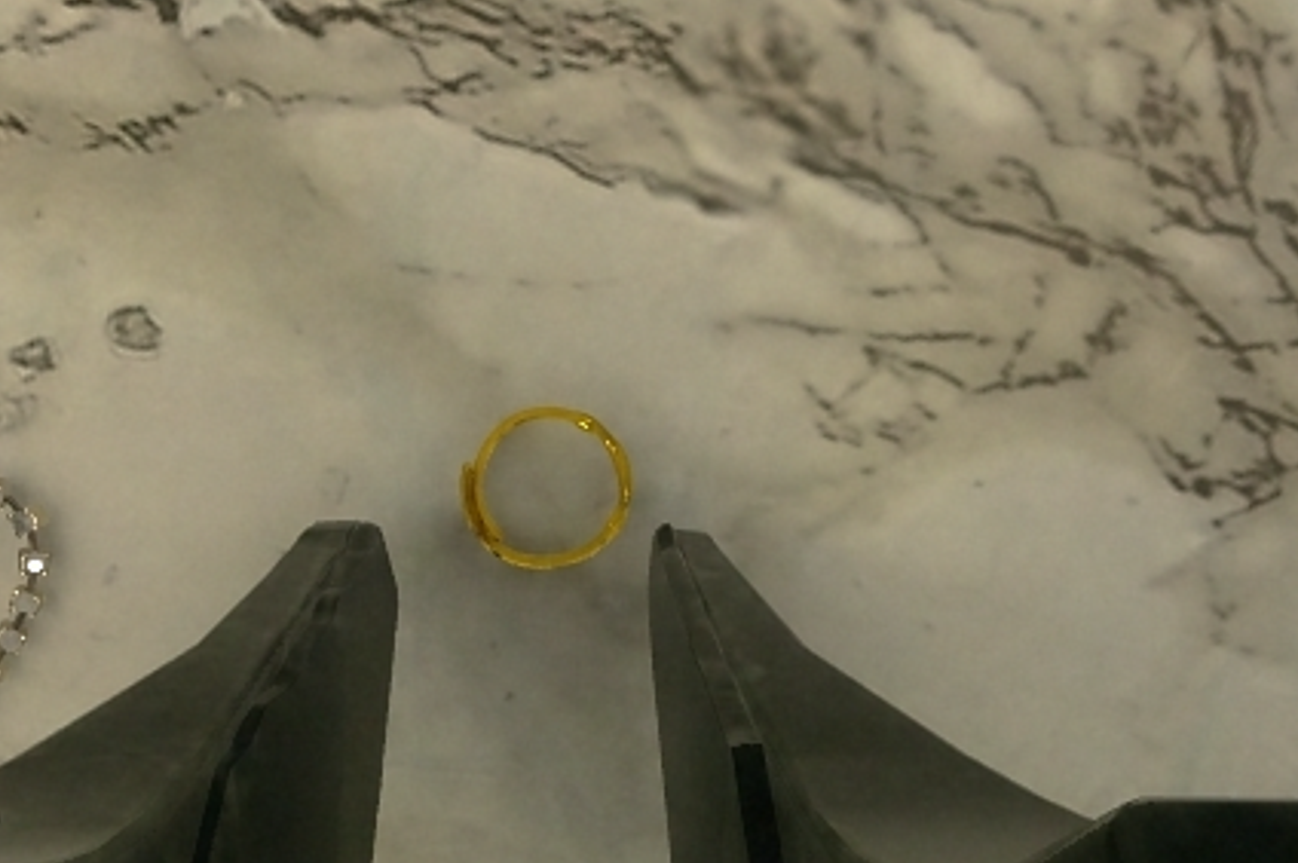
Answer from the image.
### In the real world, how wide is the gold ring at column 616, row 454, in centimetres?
2.0 centimetres

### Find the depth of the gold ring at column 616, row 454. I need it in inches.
6.5 inches

